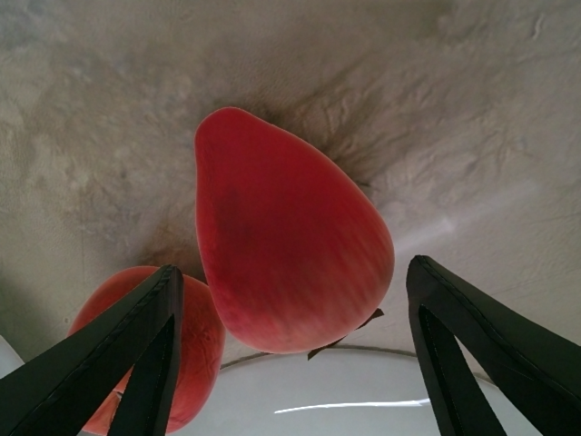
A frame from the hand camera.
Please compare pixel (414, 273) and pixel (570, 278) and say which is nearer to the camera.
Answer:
Pixel (414, 273).
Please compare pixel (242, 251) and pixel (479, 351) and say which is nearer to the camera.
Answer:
Pixel (479, 351).
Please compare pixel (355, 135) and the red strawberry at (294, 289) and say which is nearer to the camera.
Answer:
The red strawberry at (294, 289).
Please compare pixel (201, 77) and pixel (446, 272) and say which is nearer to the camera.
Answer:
Pixel (446, 272).
